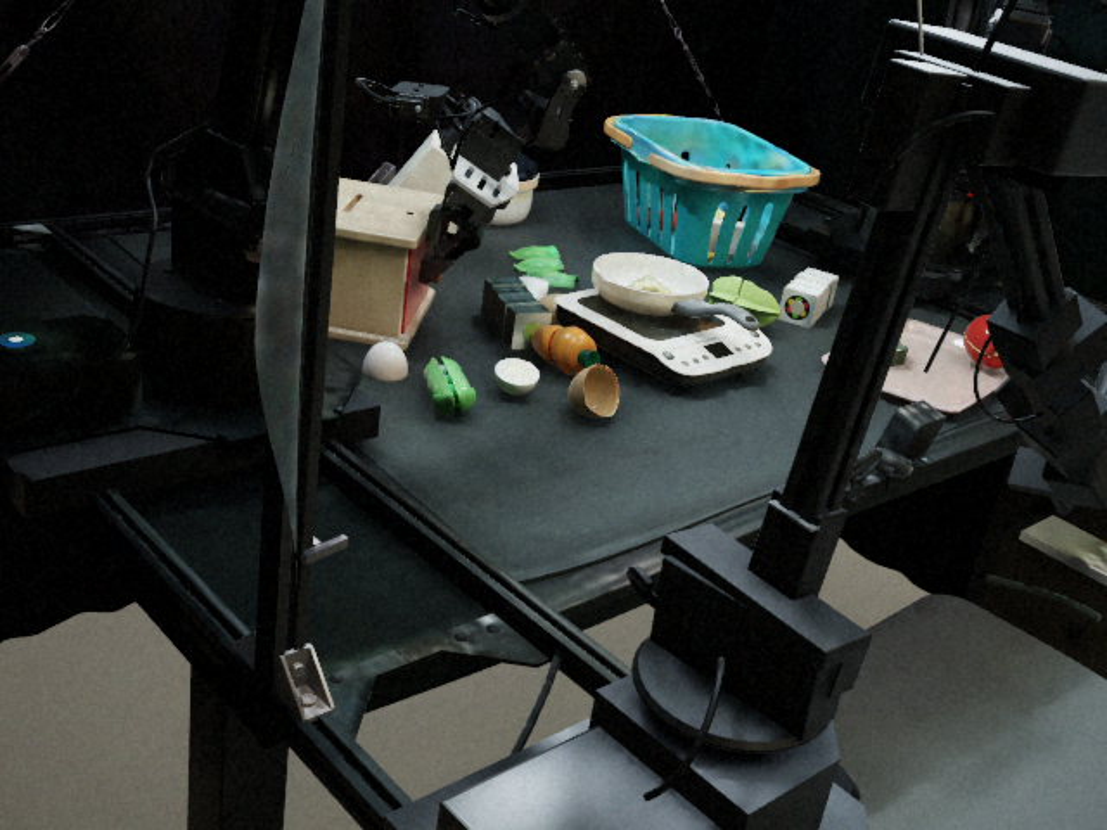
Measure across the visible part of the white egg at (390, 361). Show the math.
Actual size ≈ 3.7 cm
Opposite edges: (363, 361), (406, 361)
Size in pixels = 406 − 363 = 43 px
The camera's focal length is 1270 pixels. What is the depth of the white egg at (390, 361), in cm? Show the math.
Distance = focal length × actual size ÷ size in pixels = 1270 × 3.7 ÷ 43 = 109.3 cm
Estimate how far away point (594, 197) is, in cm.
171.4
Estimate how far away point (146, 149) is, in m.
1.33
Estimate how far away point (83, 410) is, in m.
0.87
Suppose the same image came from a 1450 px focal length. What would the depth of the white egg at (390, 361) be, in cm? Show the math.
Distance = focal length × actual size ÷ size in pixels = 1450 × 3.7 ÷ 43 = 124.8 cm
